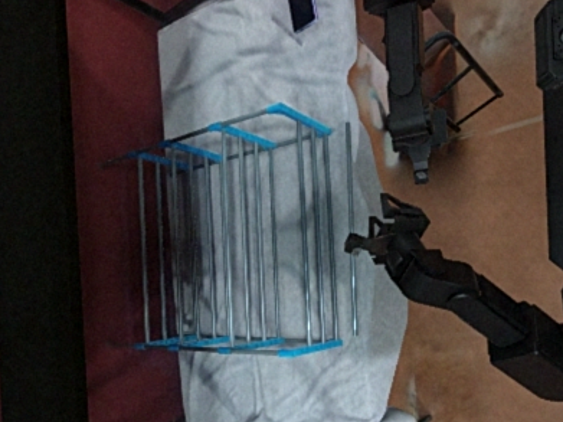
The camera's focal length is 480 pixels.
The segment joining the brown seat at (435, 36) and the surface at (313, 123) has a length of 34 centimeters.
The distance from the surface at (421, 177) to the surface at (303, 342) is 59 centimeters.
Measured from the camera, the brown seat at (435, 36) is 124 centimeters away.
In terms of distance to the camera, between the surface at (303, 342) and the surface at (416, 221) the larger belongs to the surface at (303, 342).
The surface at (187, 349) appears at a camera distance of 123 centimeters.
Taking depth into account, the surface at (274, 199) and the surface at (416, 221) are 65 centimeters apart.
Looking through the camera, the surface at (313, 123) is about 126 centimeters away.
